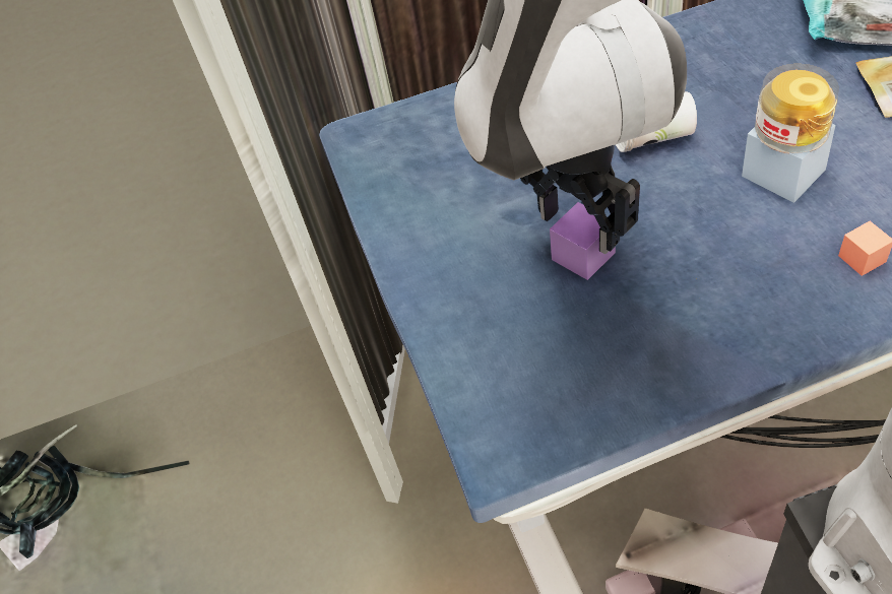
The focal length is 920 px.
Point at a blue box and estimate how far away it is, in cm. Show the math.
Position in the image: (776, 173)
Endpoints: (744, 153), (826, 165)
Size in the image = sqrt((826 - 744)^2 + (165 - 153)^2) = 83 px
Physical size ≈ 10.1 cm
Distance from the camera = focal length * physical size / size in the image = 920 * 10.1 / 83 = 112.0 cm
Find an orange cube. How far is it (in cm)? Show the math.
Position in the image: (875, 252)
Endpoints: (850, 265), (880, 230)
Size in the image = sqrt((880 - 850)^2 + (265 - 230)^2) = 46 px
Physical size ≈ 4.8 cm
Distance from the camera = focal length * physical size / size in the image = 920 * 4.8 / 46 = 96.0 cm
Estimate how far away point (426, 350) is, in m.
0.958
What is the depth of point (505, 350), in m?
0.950
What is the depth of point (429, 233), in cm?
106.2
